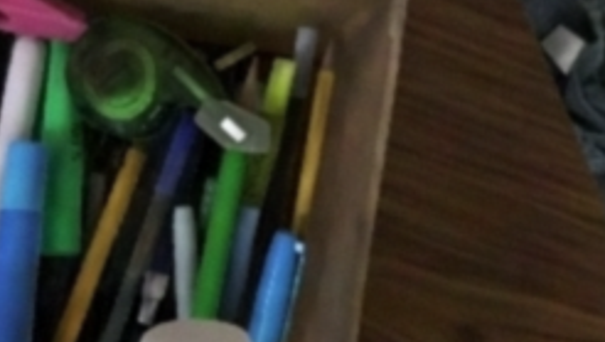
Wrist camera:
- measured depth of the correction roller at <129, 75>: 9 inches
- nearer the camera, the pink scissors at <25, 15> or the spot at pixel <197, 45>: the pink scissors at <25, 15>
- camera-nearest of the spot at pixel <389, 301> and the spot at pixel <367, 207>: the spot at pixel <367, 207>
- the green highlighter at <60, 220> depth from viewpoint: 9 inches
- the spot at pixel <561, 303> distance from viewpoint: 13 inches
